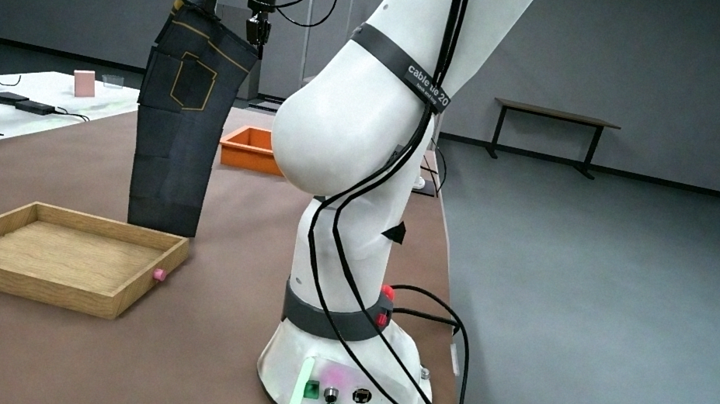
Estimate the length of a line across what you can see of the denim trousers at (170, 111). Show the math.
Actual size ≈ 14.5 cm
Edges: (137, 99), (223, 130)
Apparent size = √((223 − 137)² + (130 − 99)²) = 91 px
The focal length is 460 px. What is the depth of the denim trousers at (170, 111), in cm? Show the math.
Distance from the camera = focal length × actual size / apparent size = 460 × 14.5 / 91 = 73.3 cm
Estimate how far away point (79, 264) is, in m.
0.762
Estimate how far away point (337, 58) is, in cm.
41.6
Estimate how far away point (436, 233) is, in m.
1.220
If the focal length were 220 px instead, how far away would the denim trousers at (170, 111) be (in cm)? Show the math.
Distance from the camera = focal length × actual size / apparent size = 220 × 14.5 / 91 = 35.1 cm
